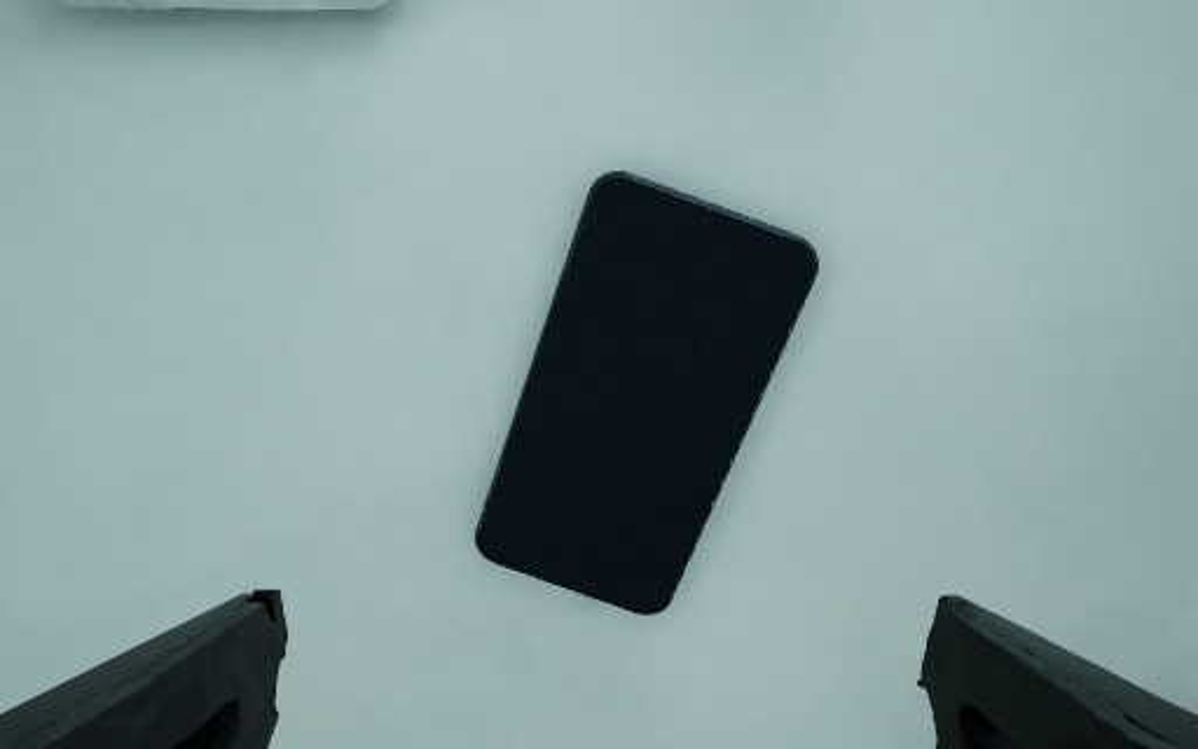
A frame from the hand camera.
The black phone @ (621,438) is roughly 8 cm across.
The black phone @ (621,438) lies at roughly 24 cm from the camera.
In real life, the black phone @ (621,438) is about 15 cm long.
